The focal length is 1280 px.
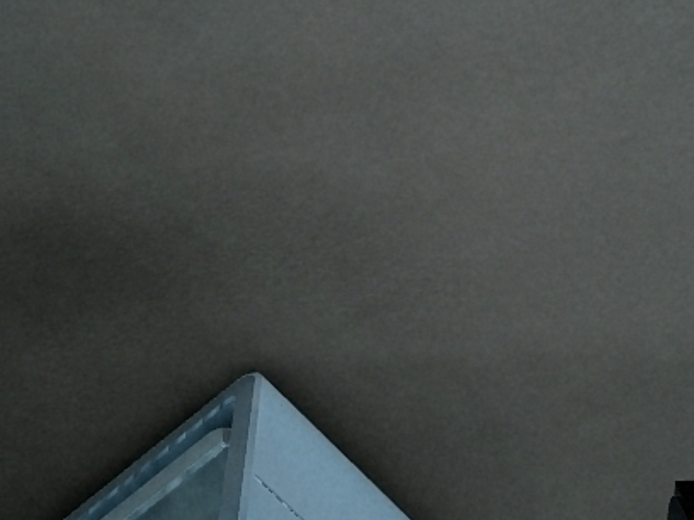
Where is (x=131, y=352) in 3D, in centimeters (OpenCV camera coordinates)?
(-8.4, 3.6, 51.3)

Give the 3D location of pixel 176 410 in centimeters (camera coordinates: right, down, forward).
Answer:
(-6.8, 6.0, 52.5)

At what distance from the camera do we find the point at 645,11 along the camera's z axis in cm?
45.0

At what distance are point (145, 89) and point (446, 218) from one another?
12.1 cm

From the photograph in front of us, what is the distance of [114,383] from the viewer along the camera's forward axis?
520mm

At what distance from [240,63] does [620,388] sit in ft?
0.662

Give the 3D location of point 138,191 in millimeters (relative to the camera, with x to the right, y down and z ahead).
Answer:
(-77, -26, 484)

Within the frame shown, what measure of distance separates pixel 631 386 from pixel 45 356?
234 mm

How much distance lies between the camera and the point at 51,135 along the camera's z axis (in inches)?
18.68

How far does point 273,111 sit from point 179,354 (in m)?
0.109

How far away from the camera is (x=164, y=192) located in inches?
19.05

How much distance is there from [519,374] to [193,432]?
131 millimetres

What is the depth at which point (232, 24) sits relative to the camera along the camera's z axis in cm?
45.5

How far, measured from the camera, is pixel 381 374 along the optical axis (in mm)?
517

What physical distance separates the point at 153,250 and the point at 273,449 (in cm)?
9.0

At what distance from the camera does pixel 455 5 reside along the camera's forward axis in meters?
0.451

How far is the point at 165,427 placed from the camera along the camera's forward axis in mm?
528

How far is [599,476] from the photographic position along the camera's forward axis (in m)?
0.537
